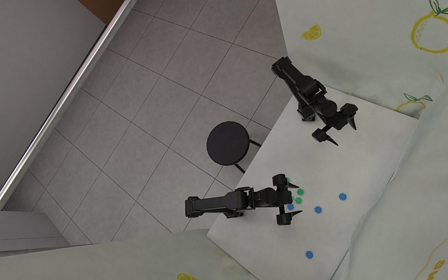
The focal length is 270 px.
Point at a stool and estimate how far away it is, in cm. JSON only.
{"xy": [229, 148], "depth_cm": 183.6}
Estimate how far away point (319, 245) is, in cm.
121.4
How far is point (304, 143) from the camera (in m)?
1.368
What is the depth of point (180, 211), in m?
2.363
